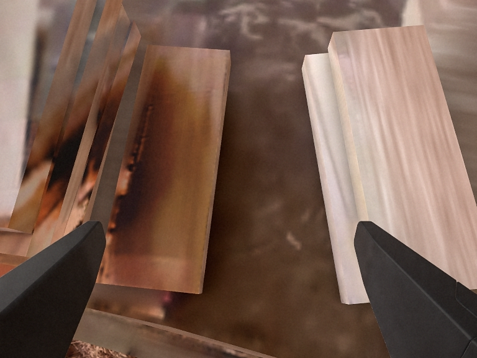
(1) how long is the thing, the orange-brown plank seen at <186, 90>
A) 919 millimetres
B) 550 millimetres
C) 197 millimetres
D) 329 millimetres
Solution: C
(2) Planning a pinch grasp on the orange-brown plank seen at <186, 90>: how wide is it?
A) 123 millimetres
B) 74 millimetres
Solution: B
